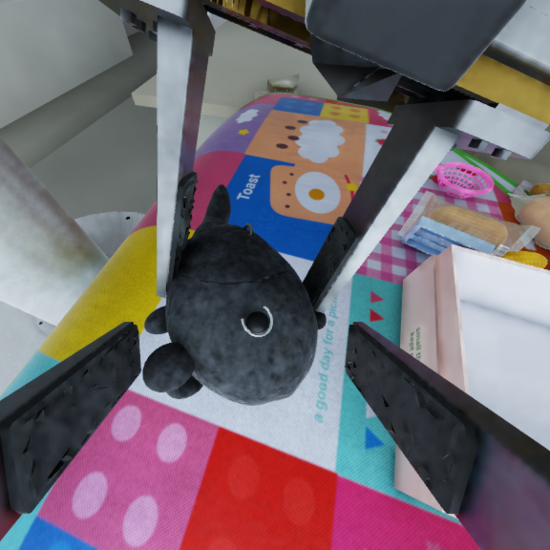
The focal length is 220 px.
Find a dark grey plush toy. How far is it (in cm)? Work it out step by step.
Position in the image: (246, 302)
Edges: (173, 280), (315, 355)
Size in the image = sqrt((315 - 173)^2 + (355 - 280)^2) = 161 px
Real size ≈ 6.5 cm
Depth = focal length * real size / size in the image = 220 * 6.5 / 161 = 8.9 cm
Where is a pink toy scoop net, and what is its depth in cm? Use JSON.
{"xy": [445, 180], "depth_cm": 31.5}
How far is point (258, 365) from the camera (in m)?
0.077
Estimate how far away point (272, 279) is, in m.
0.089
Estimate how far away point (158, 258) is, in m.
0.091
